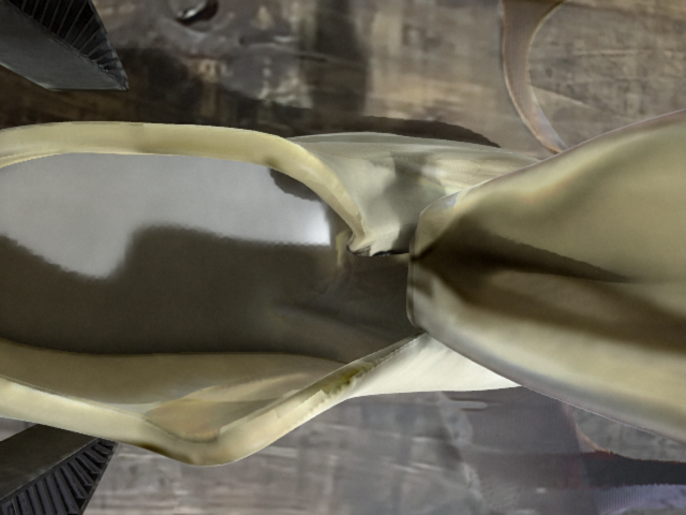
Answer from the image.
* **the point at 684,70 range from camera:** 26.9 cm.
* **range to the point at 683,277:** 10.6 cm.
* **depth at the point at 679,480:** 26.2 cm.
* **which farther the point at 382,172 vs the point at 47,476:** The point at 382,172.
